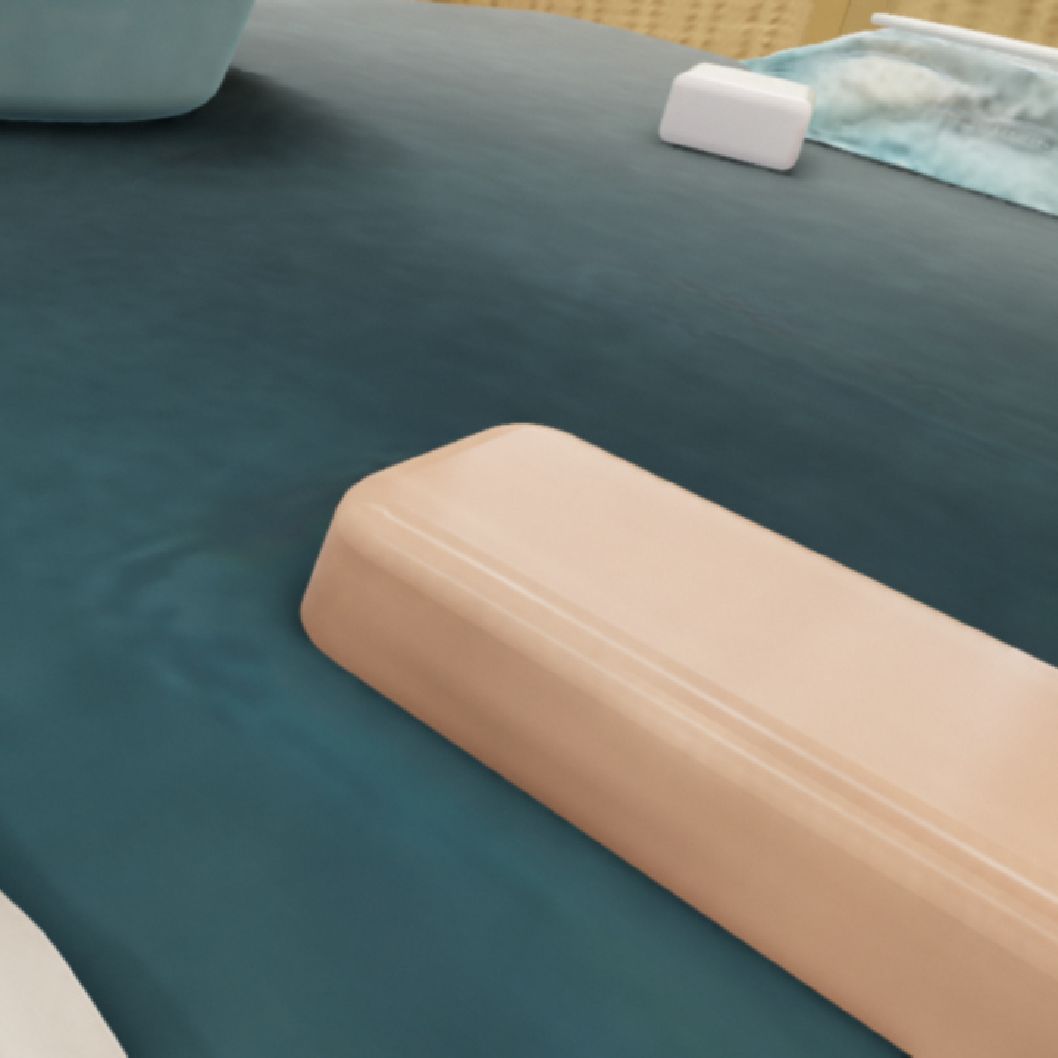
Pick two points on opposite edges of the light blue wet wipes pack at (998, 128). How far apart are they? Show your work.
Actual span: about 6.5 cm
Opposite edges: (984, 193), (1019, 41)
Apparent span = sqrt((1019 - 984)^2 + (193 - 41)^2) = 156 px
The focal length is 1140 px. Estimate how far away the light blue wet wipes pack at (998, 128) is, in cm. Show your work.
Distance = focal length * actual span / apparent span = 1140 * 6.5 / 156 = 47.5 cm
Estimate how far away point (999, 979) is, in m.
0.083
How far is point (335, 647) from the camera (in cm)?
11.8
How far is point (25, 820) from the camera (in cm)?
9.3
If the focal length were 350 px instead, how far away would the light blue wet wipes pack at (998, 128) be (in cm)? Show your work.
Distance = focal length * actual span / apparent span = 350 * 6.5 / 156 = 14.6 cm
